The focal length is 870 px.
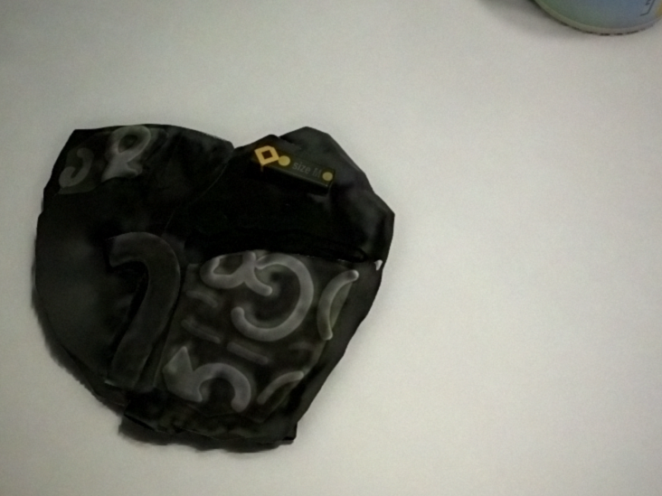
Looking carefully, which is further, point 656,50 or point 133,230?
point 656,50

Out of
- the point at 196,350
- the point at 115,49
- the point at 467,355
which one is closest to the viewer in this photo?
the point at 196,350

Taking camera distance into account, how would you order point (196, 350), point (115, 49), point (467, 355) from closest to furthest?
point (196, 350), point (467, 355), point (115, 49)

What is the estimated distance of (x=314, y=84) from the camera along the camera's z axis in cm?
55.3

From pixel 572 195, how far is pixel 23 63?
0.354 metres

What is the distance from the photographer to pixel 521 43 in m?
0.569

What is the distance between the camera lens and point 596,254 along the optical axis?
502mm

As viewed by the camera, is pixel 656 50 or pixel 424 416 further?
pixel 656 50

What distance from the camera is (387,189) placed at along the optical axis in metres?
0.519

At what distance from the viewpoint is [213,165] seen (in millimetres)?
503

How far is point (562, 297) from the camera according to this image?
0.490 m

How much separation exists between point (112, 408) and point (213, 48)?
0.798 feet

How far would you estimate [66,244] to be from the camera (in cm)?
47.6

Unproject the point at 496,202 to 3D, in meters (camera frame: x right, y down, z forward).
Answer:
(0.099, -0.027, 0.516)

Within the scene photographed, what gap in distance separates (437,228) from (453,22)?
0.511 ft

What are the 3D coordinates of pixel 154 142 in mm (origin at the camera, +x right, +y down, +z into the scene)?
(-103, -62, 505)

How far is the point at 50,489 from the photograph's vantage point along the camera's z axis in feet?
1.441

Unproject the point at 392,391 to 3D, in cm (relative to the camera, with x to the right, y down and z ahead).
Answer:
(3.3, 7.7, 46.4)

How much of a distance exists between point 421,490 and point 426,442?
0.081 feet

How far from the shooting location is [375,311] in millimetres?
484

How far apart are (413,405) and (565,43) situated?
26.7cm

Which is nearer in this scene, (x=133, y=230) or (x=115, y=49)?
(x=133, y=230)

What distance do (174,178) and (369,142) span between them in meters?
0.123
